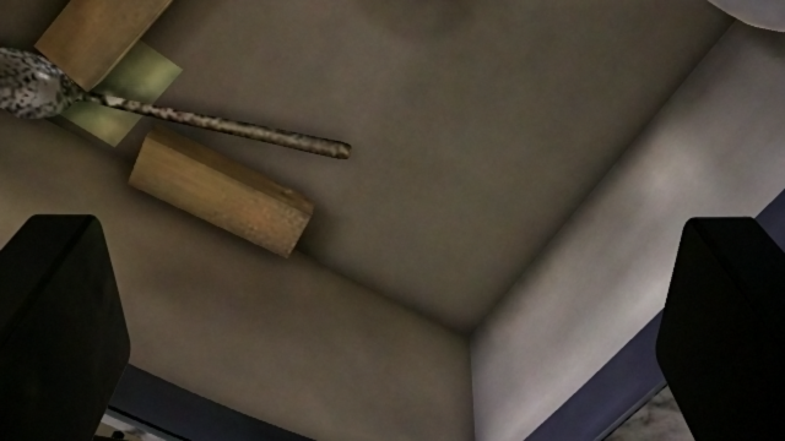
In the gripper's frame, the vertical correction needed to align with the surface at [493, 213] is 0.108 m down.
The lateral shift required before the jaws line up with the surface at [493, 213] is 0.045 m to the right.
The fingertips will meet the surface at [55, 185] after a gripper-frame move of 0.134 m to the left, 0.081 m down and 0.172 m forward.
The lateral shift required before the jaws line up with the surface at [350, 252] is 0.020 m to the left.
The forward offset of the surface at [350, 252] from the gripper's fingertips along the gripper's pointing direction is 0.200 m.
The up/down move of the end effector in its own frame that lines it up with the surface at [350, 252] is 0.131 m down.
